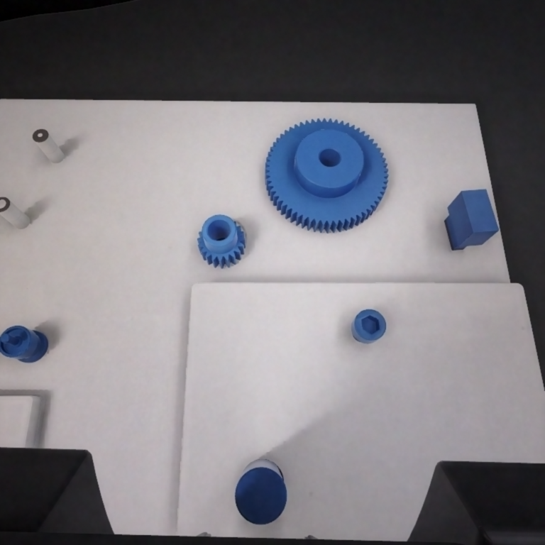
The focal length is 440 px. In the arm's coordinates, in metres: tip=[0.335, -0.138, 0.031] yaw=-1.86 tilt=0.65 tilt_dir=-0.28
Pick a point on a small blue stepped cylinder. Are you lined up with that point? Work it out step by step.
Small blue stepped cylinder: pixel (37, 342)
Where the gripper would land if it went straight down: (258, 529)
Offset right in the picture ≈ -0.099 m
Offset up in the picture ≈ 0.069 m
Picture right, in the arm's axes = (cos(yaw), sin(yaw)) = (cos(-1.86), sin(-1.86)) = (-0.285, -0.958)
Picture up, in the arm's axes = (-sin(yaw), cos(yaw)) = (0.958, -0.285)
Move = offset right × picture right + offset up × picture up = -0.099 × (-0.285, -0.958) + 0.069 × (0.958, -0.285) = (0.094, 0.075) m
New position = tip + move = (0.335, -0.138) + (0.094, 0.075) = (0.429, -0.063) m
Length of the move = √(0.094² + 0.075²) = 0.120 m
Lined up (within 0.02 m)? 0.120 ≥ 0.02, so no
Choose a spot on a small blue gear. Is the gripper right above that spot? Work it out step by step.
Small blue gear: pixel (222, 250)
Where the gripper would land if it went straight down: (258, 529)
Offset right in the picture ≈ -0.021 m
Offset up in the picture ≈ 0.112 m
Picture right, in the arm's axes = (cos(yaw), sin(yaw)) = (cos(-1.86), sin(-1.86)) = (-0.285, -0.958)
Picture up, in the arm's axes = (-sin(yaw), cos(yaw)) = (0.958, -0.285)
Move = offset right × picture right + offset up × picture up = -0.021 × (-0.285, -0.958) + 0.112 × (0.958, -0.285) = (0.113, -0.012) m
New position = tip + move = (0.335, -0.138) + (0.113, -0.012) = (0.448, -0.150) m
Length of the move = √(0.113² + (-0.012)²) = 0.114 m
Lined up (within 0.02 m)? 0.114 ≥ 0.02, so no
